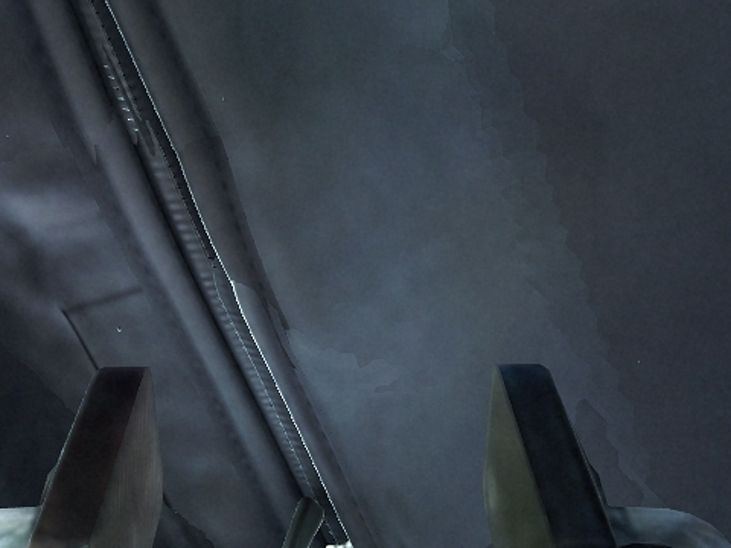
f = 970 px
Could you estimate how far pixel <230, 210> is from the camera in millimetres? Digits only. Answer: 171
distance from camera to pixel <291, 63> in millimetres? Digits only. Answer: 163
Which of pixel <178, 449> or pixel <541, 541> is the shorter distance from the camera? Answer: pixel <541, 541>
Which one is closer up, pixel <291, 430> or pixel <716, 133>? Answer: pixel <716, 133>
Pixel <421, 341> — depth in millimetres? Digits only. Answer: 183
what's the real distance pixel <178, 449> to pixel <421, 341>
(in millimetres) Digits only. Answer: 53
